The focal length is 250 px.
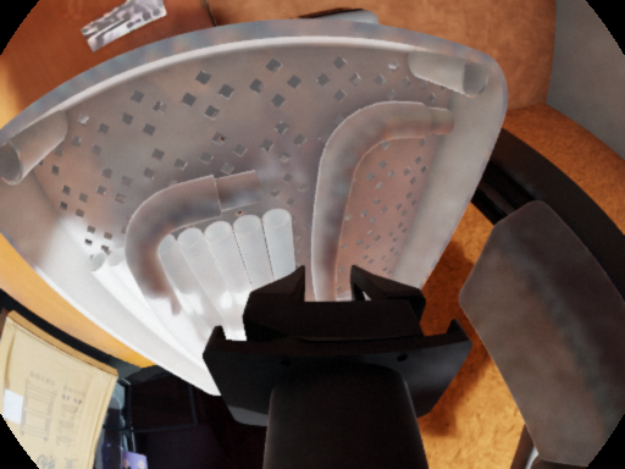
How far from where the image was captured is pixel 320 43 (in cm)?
9.0

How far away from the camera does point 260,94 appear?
0.335 ft

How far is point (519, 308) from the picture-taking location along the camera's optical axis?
16.2cm

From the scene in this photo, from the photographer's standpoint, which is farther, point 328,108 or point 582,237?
point 582,237

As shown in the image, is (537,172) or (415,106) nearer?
(415,106)

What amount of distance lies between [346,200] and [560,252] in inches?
7.71

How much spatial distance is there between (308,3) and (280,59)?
0.87 metres

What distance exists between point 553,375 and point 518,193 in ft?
0.71

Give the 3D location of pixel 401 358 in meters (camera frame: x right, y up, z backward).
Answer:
(0.032, -0.044, -0.077)

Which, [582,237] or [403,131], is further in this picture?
[582,237]

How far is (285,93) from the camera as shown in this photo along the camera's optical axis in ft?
0.34

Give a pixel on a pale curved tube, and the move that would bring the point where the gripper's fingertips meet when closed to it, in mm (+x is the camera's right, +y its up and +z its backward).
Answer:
(357, 138), offset (10, 75, 66)

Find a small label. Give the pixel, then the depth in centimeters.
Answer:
(138, 15), 9.3 centimeters

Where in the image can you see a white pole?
(281, 246)

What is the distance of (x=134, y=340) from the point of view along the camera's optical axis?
154 millimetres

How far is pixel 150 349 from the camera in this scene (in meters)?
0.17

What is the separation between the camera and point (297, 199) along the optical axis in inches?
6.06

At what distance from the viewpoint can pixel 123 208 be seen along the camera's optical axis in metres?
0.12

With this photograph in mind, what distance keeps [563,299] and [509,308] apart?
0.06m

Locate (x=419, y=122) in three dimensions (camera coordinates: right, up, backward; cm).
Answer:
(5.7, 6.0, -11.5)
